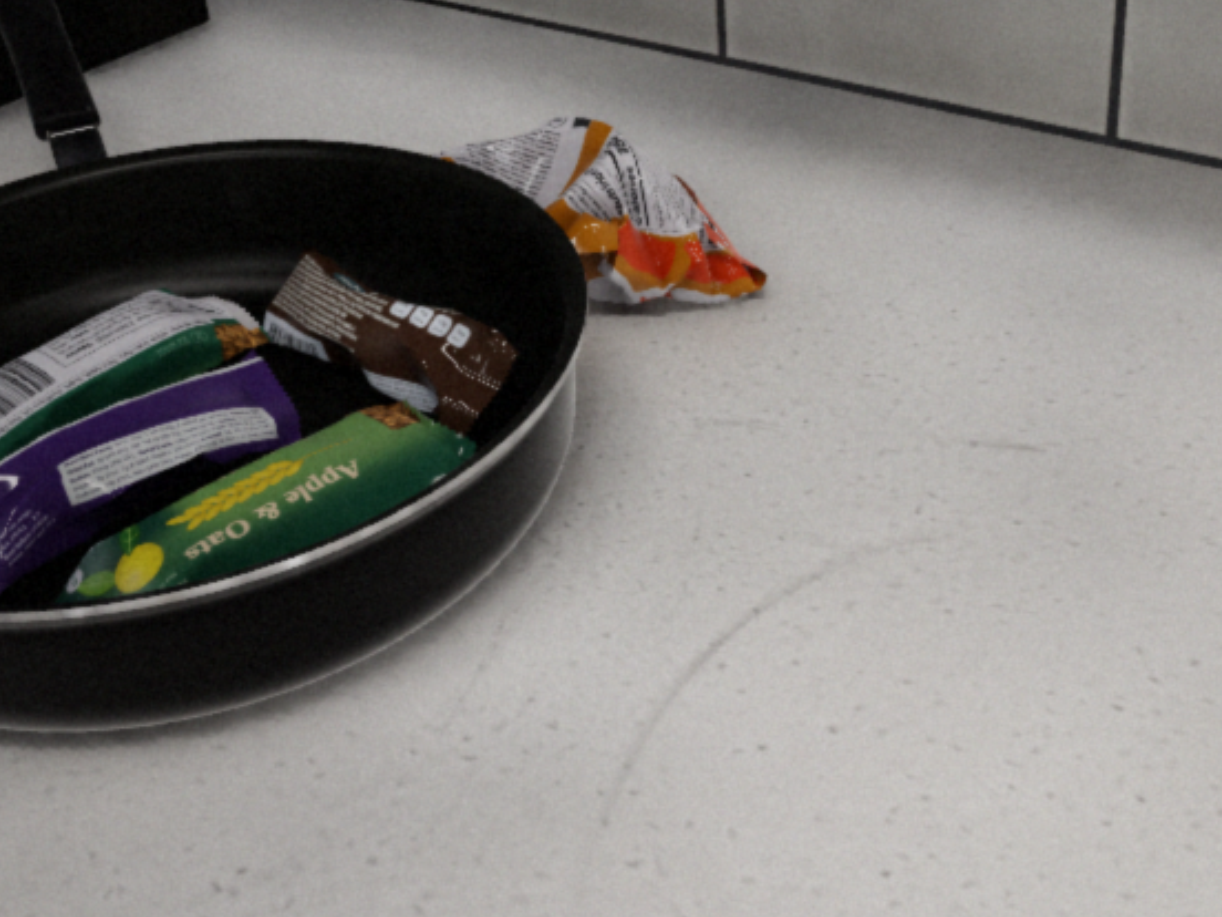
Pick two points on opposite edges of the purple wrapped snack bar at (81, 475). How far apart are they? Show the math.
Physical size: about 3.4 cm
Endpoints: (57, 428), (108, 524)
Size in the image = sqrt((108 - 57)^2 + (524 - 428)^2) = 109 px
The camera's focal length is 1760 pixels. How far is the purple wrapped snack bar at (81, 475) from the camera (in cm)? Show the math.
Depth = focal length * physical size / size in the image = 1760 * 3.4 / 109 = 54.9 cm
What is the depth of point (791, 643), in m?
0.50
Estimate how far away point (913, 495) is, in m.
0.56
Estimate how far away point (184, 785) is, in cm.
46.8
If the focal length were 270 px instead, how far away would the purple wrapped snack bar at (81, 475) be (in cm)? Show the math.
Depth = focal length * physical size / size in the image = 270 * 3.4 / 109 = 8.4 cm
